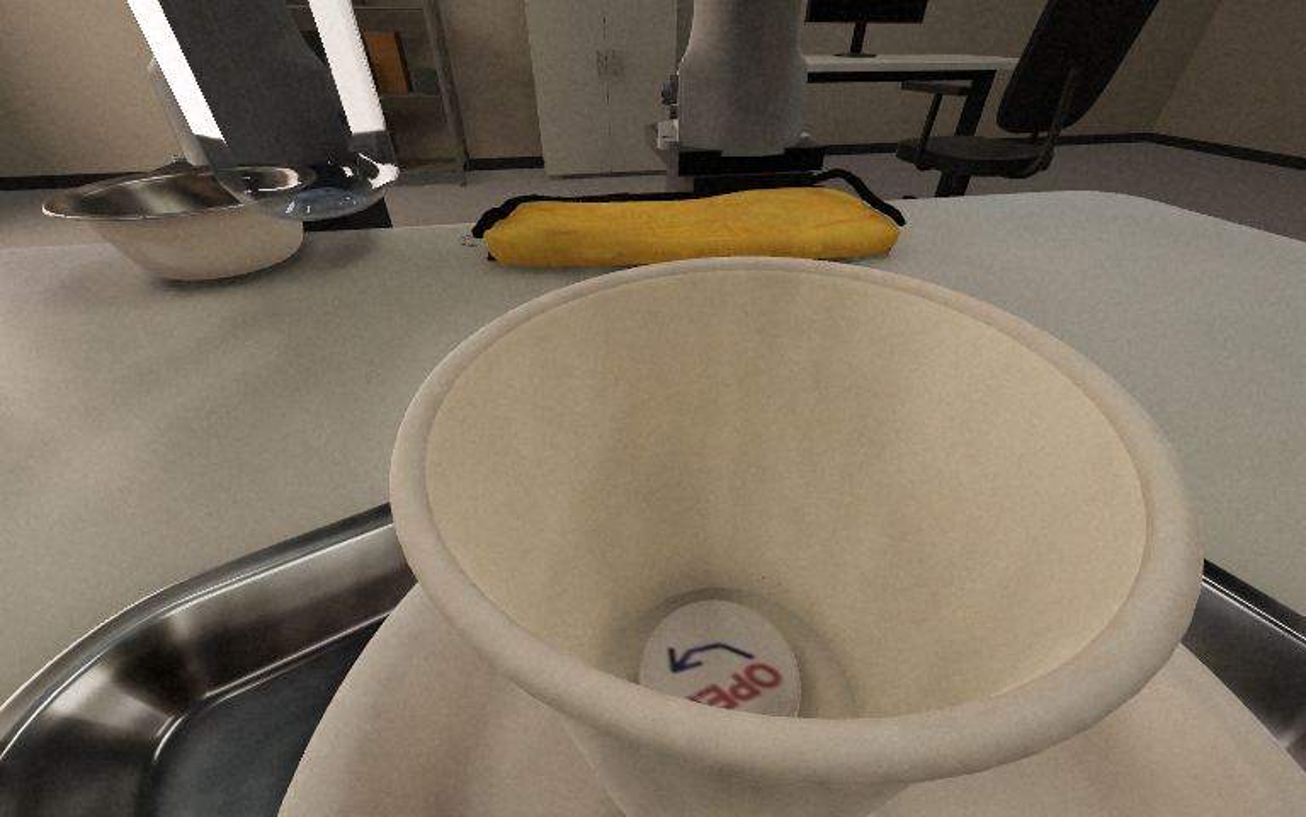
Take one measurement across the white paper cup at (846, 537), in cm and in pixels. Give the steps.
True span ≈ 5.9 cm
Edges: (397, 537), (1202, 537)
Span in the image = 1202 - 397 = 805 px
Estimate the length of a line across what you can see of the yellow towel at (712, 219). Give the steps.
True span ≈ 29.4 cm
Edges: (468, 234), (897, 209)
Span in the image = sqrt((897 - 468)^2 + (234 - 209)^2) = 430 px
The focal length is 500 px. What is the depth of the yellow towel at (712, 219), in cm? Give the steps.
Depth = focal length * true span / span in the image = 500 * 29.4 / 430 = 34.2 cm
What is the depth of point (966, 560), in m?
0.07
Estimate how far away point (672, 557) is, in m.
0.12
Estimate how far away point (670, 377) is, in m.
0.09
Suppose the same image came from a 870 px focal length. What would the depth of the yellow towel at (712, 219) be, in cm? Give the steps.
Depth = focal length * true span / span in the image = 870 * 29.4 / 430 = 59.5 cm
